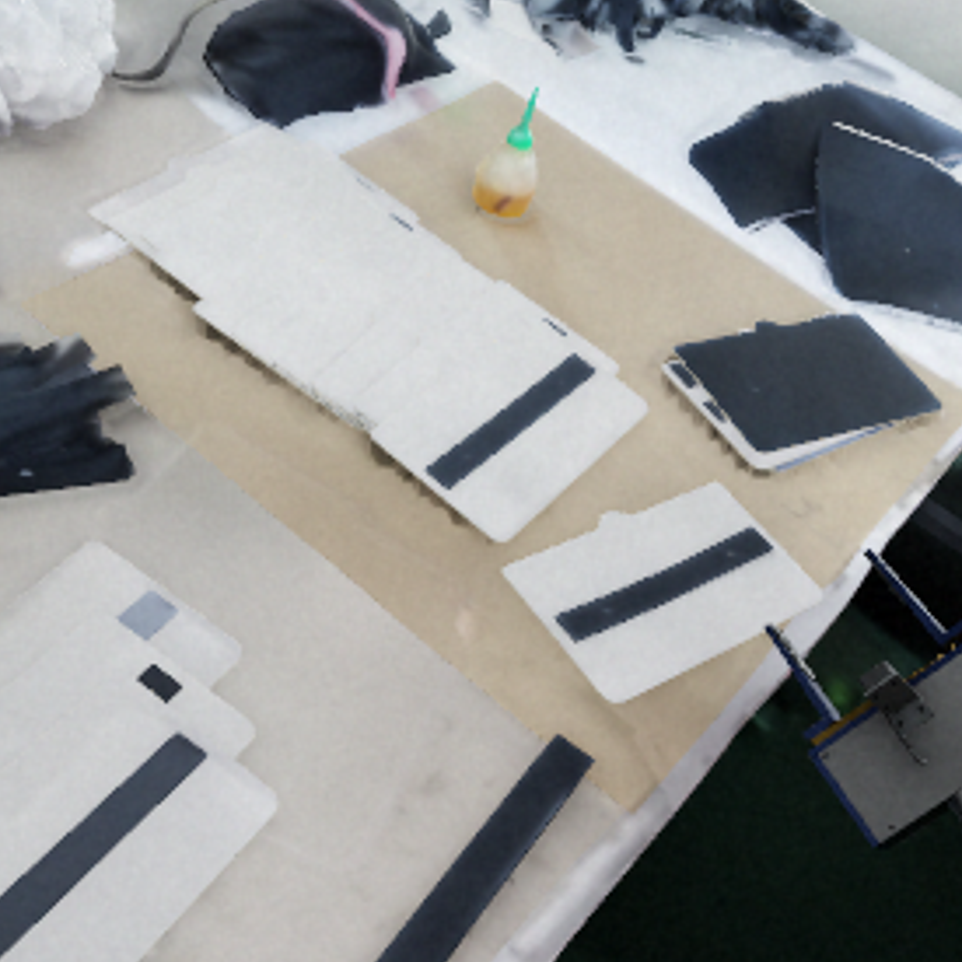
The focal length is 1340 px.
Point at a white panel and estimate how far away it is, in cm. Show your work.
Pixel: (526, 456)
Opposite edges: (451, 360), (569, 485)
Size in pixels = sqrt((569 - 451)**2 + (485 - 360)**2) = 172 px
True size ~ 17.4 cm
Depth = focal length * true size / size in pixels = 1340 * 17.4 / 172 = 135.6 cm
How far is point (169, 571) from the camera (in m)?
1.089
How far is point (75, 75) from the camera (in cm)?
138.2
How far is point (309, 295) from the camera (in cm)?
132.7
